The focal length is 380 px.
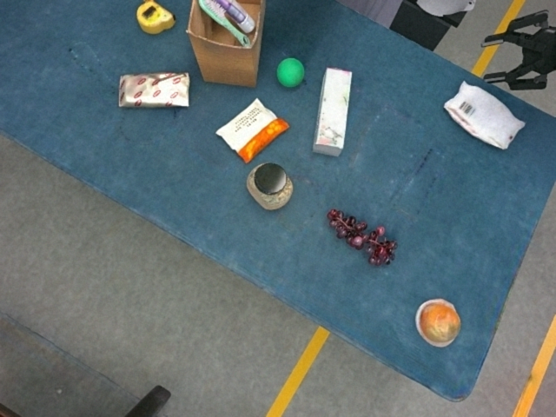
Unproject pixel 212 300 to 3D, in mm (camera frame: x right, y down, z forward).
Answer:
(-261, 365, 1498)

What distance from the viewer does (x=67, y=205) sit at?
155.3cm

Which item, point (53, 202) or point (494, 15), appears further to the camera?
point (494, 15)

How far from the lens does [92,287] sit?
4.867 feet

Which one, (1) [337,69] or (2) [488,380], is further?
(2) [488,380]

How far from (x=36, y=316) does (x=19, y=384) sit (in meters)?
0.24

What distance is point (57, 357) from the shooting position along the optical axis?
141.9cm

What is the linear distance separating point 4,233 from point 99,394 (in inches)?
29.30

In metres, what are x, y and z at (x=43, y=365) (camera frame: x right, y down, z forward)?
(-0.877, 0.587, 1.410)

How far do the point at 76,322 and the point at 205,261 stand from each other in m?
0.54

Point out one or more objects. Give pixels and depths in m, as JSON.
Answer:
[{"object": "long white box", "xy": [336, 108], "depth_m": 0.838}, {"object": "white orange packet", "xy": [258, 135], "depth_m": 0.834}, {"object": "dark red grapes", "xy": [387, 247], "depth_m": 0.785}]

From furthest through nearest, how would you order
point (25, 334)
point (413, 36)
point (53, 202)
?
1. point (53, 202)
2. point (25, 334)
3. point (413, 36)

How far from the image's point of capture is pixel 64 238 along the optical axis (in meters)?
1.52

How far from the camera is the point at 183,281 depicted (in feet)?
4.95

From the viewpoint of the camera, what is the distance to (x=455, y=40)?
6.049 feet

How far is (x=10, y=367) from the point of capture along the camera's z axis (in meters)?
1.40

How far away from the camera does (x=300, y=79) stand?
856 mm

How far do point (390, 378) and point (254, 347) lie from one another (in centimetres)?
54.2
